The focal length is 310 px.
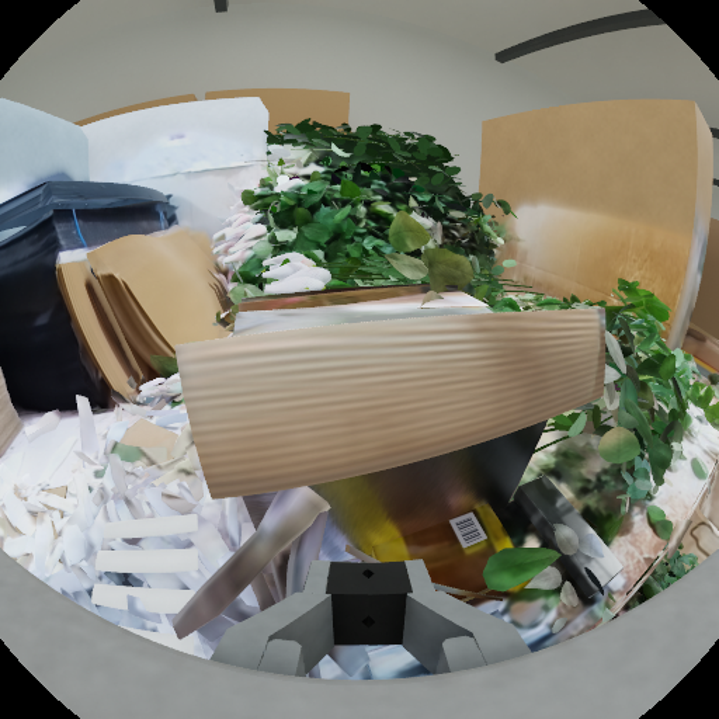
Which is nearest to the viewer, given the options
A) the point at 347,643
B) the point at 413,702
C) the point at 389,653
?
the point at 413,702

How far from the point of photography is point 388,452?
114mm

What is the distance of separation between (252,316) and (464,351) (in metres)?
0.15

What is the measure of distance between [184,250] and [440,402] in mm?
737

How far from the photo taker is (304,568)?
3.87 inches

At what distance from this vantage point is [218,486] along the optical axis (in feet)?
0.32

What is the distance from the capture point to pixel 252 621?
0.04m

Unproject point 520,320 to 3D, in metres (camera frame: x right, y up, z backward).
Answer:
(0.071, 0.017, -0.125)

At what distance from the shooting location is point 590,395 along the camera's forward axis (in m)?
0.15

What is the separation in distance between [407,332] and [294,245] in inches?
23.12

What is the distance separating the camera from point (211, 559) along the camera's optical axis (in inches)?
7.14

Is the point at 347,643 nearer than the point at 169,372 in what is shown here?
Yes

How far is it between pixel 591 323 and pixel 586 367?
0.083 ft

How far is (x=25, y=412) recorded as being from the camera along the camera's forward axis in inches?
11.11

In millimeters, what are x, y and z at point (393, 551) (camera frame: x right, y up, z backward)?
(24, -135, -191)

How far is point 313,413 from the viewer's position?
104mm

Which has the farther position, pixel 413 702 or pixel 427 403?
pixel 427 403
